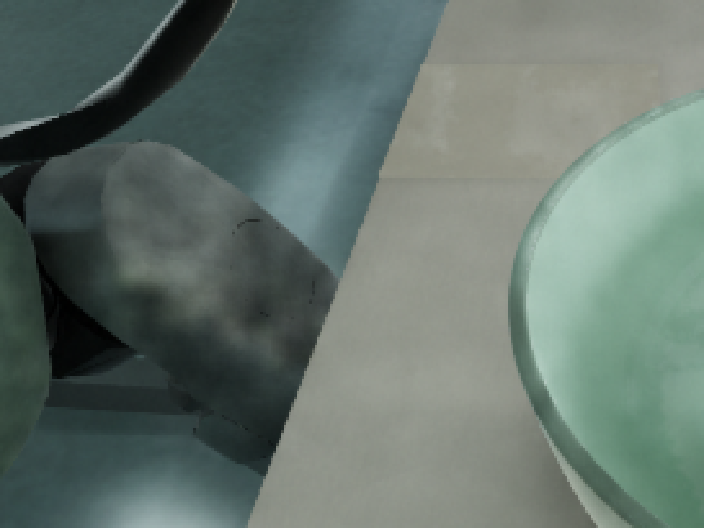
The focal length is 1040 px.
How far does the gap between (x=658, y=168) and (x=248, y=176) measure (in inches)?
59.88

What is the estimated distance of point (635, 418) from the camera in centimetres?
20.0

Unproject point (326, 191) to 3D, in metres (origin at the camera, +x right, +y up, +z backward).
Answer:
(-0.036, 0.110, -1.638)

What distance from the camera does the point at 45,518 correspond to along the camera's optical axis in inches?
49.36

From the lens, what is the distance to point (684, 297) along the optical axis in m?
0.216

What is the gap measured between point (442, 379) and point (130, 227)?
0.845 ft

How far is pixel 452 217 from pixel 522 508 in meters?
0.099

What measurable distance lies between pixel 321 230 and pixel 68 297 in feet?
3.596

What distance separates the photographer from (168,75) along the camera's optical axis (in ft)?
0.448

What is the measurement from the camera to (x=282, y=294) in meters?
0.502

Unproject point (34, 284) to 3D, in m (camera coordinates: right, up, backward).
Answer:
(-0.123, -0.009, -0.441)

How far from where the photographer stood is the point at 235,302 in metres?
0.485

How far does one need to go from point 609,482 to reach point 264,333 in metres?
0.362

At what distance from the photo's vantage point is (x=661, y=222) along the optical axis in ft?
0.693

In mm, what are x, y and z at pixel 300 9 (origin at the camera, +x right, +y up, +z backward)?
(-93, 497, -2114)

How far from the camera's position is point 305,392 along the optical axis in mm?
244

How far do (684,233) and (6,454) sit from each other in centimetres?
30.5

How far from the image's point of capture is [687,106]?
203 millimetres
